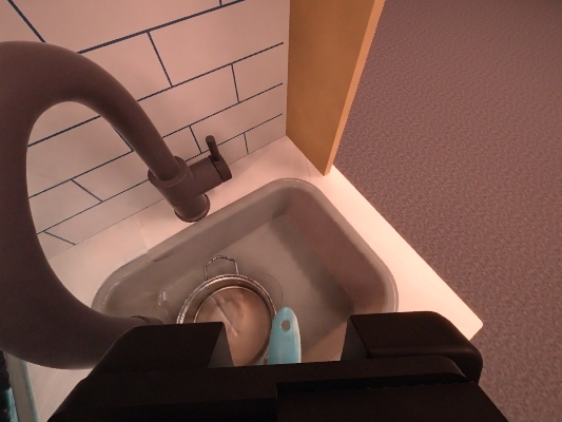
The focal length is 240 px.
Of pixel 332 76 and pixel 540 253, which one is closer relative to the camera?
pixel 332 76

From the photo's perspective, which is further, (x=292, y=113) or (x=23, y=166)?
(x=292, y=113)

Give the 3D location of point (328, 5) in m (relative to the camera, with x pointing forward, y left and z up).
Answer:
(0.155, -0.030, 0.131)

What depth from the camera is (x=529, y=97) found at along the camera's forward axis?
126.7cm

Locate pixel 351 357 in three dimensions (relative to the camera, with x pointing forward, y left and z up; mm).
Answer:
(48, -14, -29)

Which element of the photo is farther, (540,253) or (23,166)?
(540,253)

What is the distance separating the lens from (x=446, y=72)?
1.352 meters

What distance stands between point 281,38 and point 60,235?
0.259 meters

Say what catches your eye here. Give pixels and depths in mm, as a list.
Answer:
- tap lever (209, 139): 200 mm
- slotted spatula (281, 340): 139 mm

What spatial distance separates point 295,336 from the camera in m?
0.140

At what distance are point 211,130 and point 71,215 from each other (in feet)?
0.466

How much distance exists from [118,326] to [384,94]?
1.472 m

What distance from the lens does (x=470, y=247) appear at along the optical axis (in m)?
0.907

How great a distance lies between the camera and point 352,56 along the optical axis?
0.522ft

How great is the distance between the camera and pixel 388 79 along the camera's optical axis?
1320 mm

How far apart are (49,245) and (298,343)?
0.788ft

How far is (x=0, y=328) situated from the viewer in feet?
0.218

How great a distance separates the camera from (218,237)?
0.274 metres
